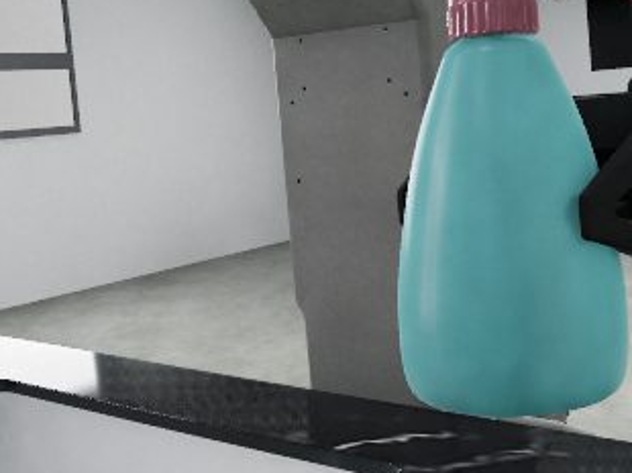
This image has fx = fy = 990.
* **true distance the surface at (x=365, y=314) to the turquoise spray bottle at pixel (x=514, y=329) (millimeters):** 621
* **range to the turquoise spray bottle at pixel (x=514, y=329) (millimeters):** 316
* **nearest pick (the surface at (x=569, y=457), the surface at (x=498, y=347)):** surface at (x=498, y=347)
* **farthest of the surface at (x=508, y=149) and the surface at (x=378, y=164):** surface at (x=378, y=164)
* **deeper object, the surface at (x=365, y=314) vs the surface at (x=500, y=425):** surface at (x=365, y=314)
